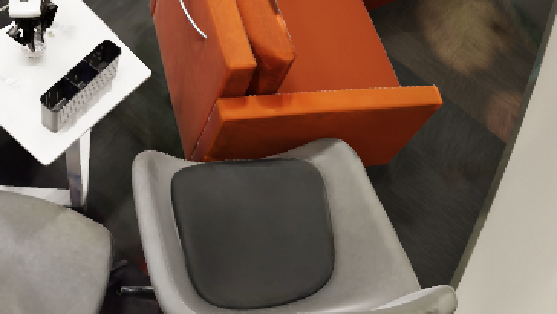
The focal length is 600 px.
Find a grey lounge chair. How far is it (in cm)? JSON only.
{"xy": [296, 251], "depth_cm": 179.3}
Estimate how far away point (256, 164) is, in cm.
187.2
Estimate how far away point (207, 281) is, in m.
1.674
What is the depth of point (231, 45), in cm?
162.4
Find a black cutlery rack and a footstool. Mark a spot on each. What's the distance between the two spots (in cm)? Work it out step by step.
Black cutlery rack: at (68, 83), depth ≈ 145.6 cm
Footstool: at (5, 262), depth ≈ 156.7 cm
Offset across the image ≈ 51.5 cm
Depth offset = 156.7 - 145.6 = 11.1 cm
Straight-line distance = √(offset across the image² + depth offset²) = √(51.5² + 11.1²) = 52.7 cm
